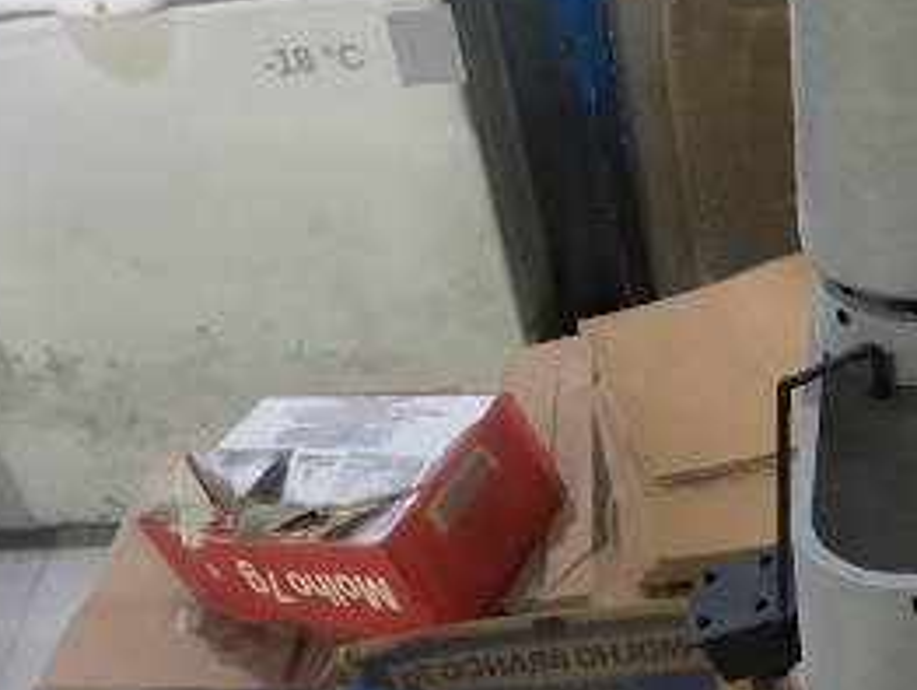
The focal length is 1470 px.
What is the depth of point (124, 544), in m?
0.960
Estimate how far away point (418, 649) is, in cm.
74.7
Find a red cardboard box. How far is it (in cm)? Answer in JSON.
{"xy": [453, 495], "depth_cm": 79.6}
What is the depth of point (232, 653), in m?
0.881
